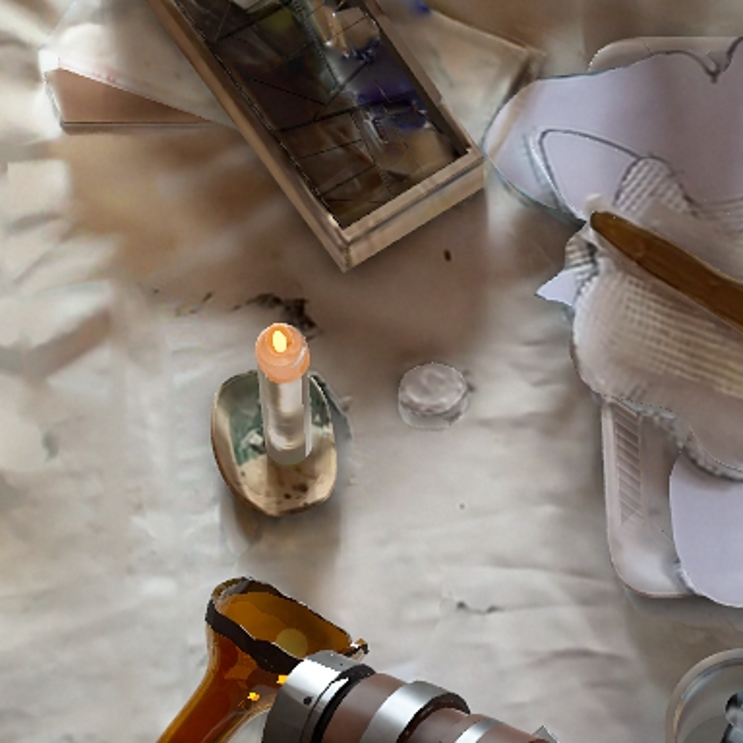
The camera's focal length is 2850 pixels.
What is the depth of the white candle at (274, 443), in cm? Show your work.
True size ≈ 7.8 cm
Edge pixels: (250, 369), (298, 512)
Apparent size = √((298 - 250)² + (512 - 369)²) = 151 px
Distance = focal length × true size / apparent size = 2850 × 7.8 / 151 = 147.2 cm
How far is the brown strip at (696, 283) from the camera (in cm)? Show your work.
True size ≈ 2.1 cm
Edge pixels: (688, 297), (710, 264)
Apparent size = √((710 - 688)² + (297 - 264)²) = 40 px
Distance = focal length × true size / apparent size = 2850 × 2.1 / 40 = 149.6 cm
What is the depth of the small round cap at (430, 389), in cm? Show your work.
True size ≈ 3.3 cm
Edge pixels: (399, 389), (464, 389)
Apparent size = 464 - 399 = 65 px
Distance = focal length × true size / apparent size = 2850 × 3.3 / 65 = 144.7 cm
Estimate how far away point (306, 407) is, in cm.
135.0
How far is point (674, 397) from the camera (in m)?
1.402
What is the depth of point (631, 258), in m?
1.424
